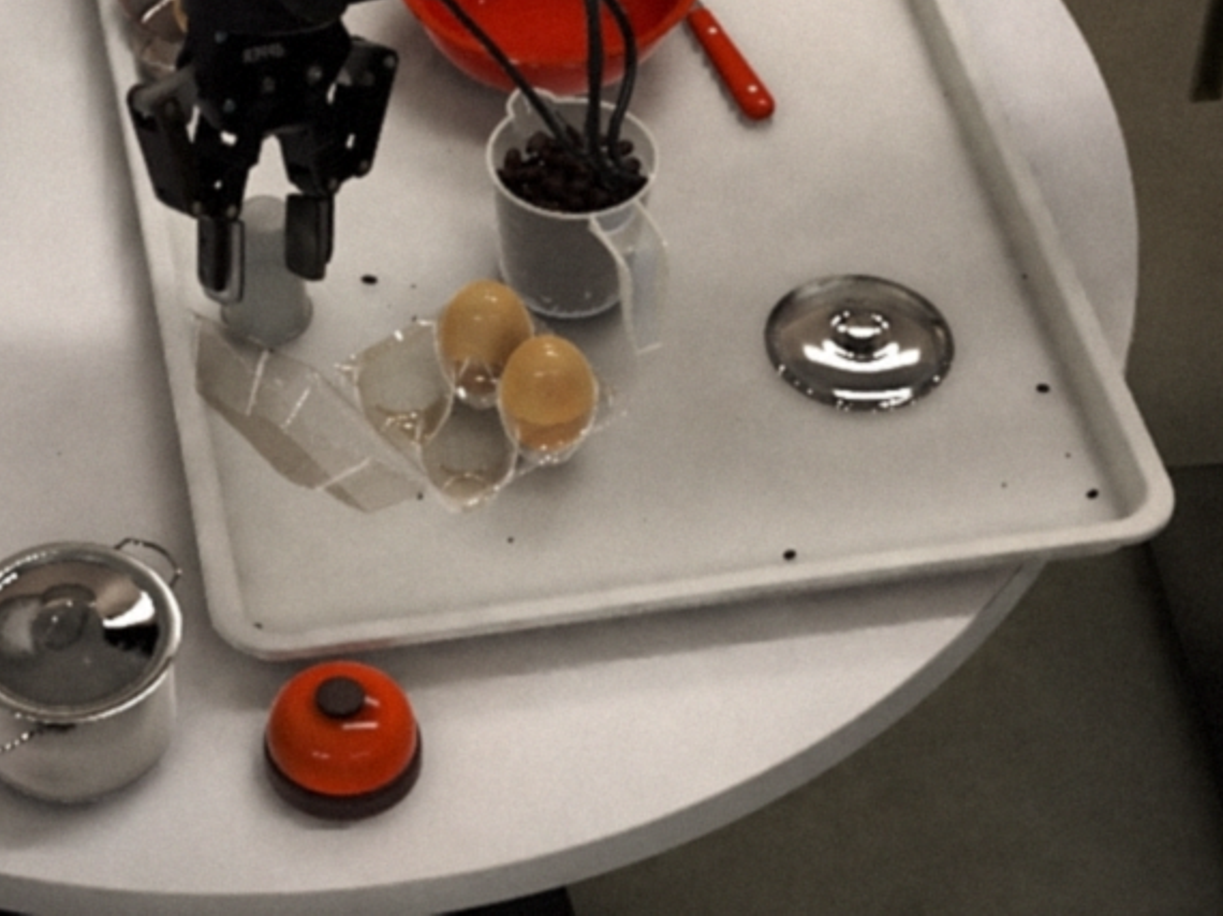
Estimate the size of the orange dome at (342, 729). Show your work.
Physical size: about 7.0 cm
Opposite edges: (342, 661), (342, 821)
Apparent size = 821 - 661 = 160 px
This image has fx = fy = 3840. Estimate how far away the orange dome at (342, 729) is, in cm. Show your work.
Depth = focal length * physical size / apparent size = 3840 * 7.0 / 160 = 168.0 cm
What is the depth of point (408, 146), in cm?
199.2
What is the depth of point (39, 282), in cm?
193.6
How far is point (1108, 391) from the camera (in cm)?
181.3
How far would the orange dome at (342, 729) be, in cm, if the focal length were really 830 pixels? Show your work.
Depth = focal length * physical size / apparent size = 830 * 7.0 / 160 = 36.3 cm
